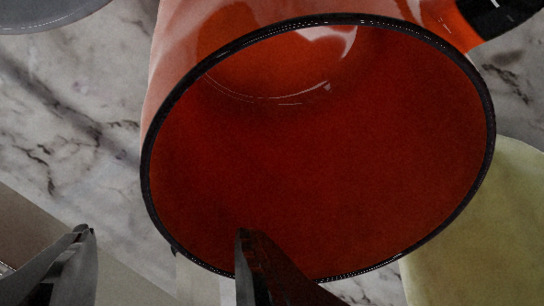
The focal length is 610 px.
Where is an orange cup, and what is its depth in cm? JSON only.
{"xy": [344, 173], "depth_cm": 20.6}
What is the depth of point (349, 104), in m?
0.23
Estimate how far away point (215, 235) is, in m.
0.18
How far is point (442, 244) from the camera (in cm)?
21.2
